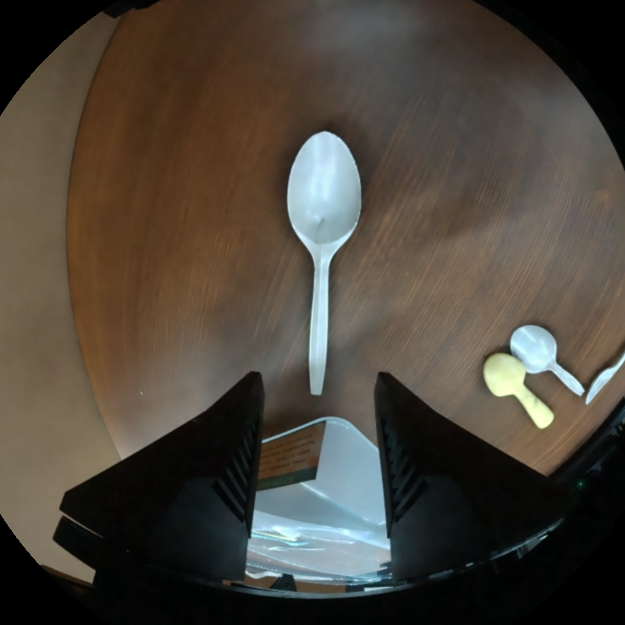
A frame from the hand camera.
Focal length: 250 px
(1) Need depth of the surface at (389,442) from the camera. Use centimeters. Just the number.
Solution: 7.6
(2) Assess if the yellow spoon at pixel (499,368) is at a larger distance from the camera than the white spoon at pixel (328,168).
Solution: Yes.
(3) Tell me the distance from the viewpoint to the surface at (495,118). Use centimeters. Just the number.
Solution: 9.0
